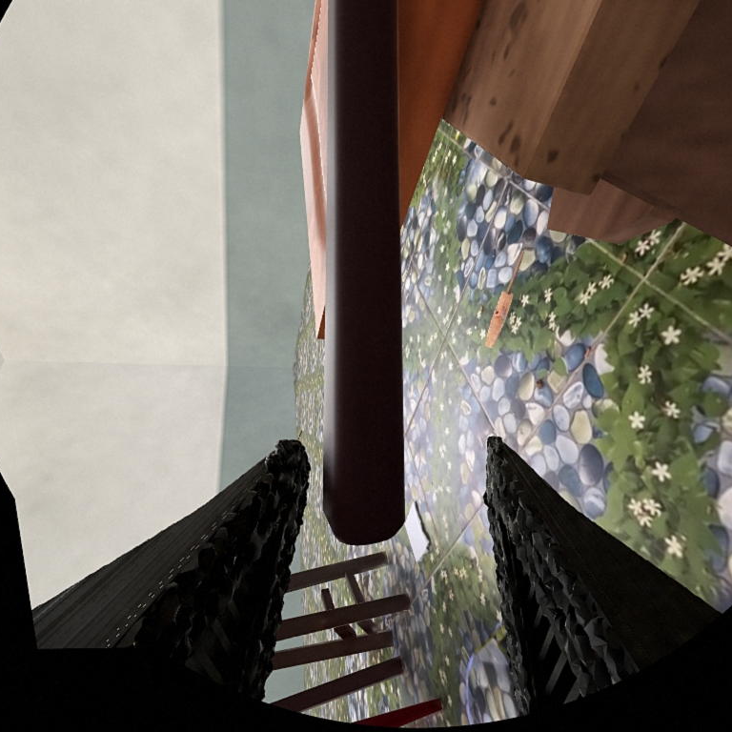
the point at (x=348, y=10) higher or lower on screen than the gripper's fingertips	higher
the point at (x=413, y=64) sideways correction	right: 0.5 centimetres
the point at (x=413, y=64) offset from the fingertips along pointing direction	4.6 centimetres
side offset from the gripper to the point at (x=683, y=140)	right: 6.3 centimetres
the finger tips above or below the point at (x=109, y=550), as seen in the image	above
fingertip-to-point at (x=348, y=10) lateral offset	left: 0.8 centimetres
